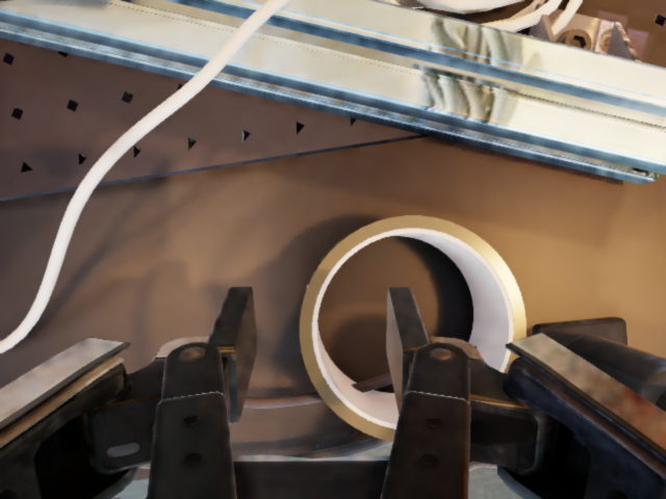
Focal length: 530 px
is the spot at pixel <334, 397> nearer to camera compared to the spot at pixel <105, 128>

Yes

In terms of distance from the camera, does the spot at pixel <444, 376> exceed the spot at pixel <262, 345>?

No

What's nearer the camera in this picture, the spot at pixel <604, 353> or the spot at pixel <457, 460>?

The spot at pixel <457, 460>

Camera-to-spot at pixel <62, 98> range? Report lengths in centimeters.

24.4 cm

